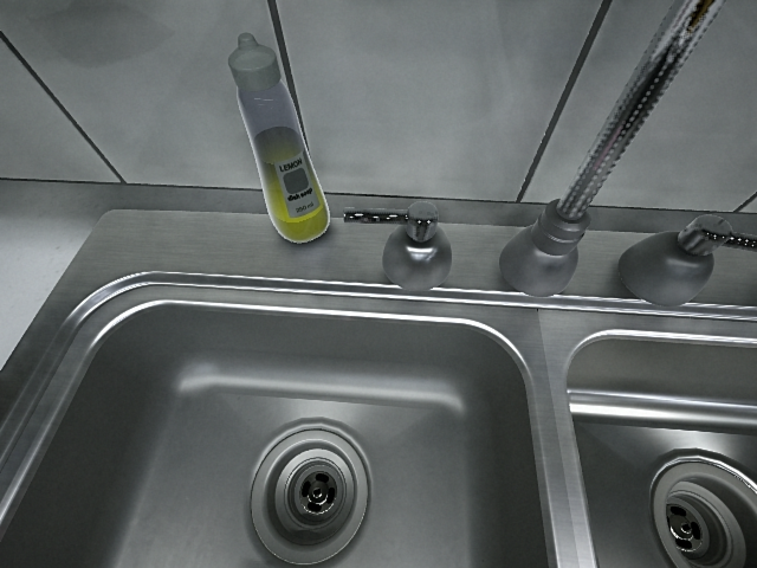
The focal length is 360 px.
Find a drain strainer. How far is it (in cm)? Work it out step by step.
Pixel: (318, 484)
Opposite edges: (299, 492), (337, 492)
Apparent size = 337 − 299 = 38 px
True size ≈ 4.1 cm
Distance = focal length × true size ÷ apparent size = 360 × 4.1 ÷ 38 = 38.8 cm
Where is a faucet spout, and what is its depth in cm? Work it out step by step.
Pixel: (641, 84)
Opposite edges: (620, 92), (651, 113)
Apparent size = √((651 − 620)² + (113 − 92)²) = 37 px
True size ≈ 1.8 cm
Distance = focal length × true size ÷ apparent size = 360 × 1.8 ÷ 37 = 17.5 cm
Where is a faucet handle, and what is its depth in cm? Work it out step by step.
Pixel: (700, 236)
Opposite edges: (714, 215), (717, 248)
Apparent size = √((717 − 714)² + (248 − 215)²) = 33 px
True size ≈ 2.3 cm
Distance = focal length × true size ÷ apparent size = 360 × 2.3 ÷ 33 = 25.1 cm
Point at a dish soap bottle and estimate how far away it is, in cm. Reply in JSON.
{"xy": [283, 141], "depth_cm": 24.4}
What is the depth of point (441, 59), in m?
0.245
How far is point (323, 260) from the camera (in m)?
0.318
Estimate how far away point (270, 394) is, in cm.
38.8
